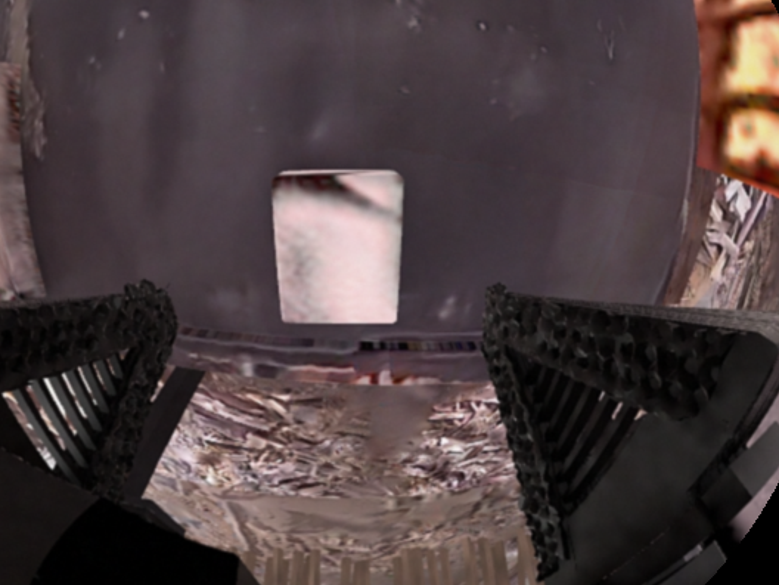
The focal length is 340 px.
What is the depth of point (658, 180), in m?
0.152
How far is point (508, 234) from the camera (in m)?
0.166
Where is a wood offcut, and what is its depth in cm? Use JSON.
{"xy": [347, 282], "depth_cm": 14.8}
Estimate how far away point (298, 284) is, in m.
0.148
